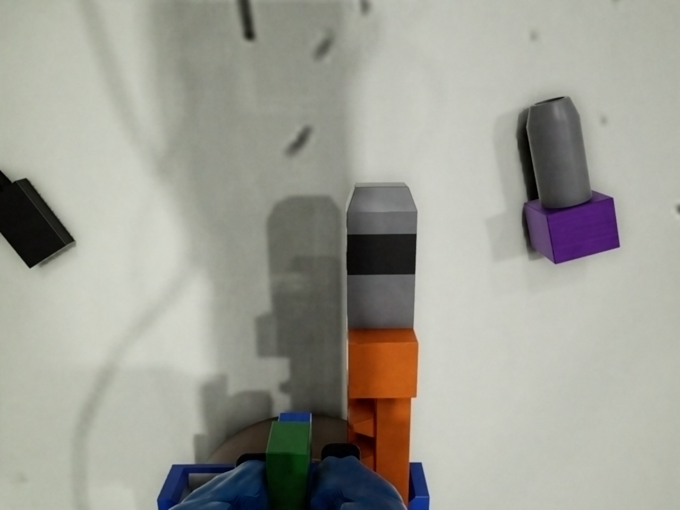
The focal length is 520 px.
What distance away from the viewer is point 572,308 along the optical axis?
186mm

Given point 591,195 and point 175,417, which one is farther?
point 175,417

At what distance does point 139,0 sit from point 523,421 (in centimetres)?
19.5

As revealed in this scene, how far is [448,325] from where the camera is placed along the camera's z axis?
0.188m

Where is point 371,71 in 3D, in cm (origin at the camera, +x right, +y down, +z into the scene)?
(1.0, -5.7, 16.3)

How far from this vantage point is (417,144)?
0.169 metres

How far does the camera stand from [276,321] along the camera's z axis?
7.35 inches

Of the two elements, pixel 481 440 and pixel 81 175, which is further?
pixel 481 440

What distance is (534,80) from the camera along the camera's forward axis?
0.537 ft

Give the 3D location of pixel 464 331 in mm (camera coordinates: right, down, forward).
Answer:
(45, 28, 188)

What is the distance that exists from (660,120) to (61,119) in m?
0.191

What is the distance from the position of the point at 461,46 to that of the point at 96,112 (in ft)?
0.380

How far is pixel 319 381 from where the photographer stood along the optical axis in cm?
19.4

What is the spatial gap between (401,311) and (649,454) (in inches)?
5.39

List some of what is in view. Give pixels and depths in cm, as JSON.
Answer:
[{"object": "bushing", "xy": [557, 222], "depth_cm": 15.6}, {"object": "wedge", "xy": [35, 229], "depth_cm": 17.0}, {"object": "rack", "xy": [392, 255], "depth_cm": 13.6}]

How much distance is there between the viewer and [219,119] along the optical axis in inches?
6.56

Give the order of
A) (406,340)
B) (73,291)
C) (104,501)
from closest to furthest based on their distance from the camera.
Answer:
1. (406,340)
2. (73,291)
3. (104,501)

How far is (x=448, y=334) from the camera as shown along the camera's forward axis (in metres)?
0.189
